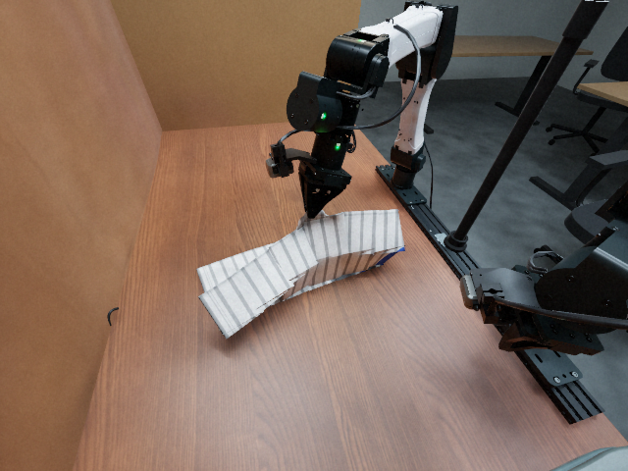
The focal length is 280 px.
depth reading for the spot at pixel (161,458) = 39.6 centimetres
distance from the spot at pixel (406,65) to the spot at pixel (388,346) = 56.5 centimetres
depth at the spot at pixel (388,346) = 52.6 centimetres
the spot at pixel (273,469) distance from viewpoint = 39.3 centimetres
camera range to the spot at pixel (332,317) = 56.4 centimetres
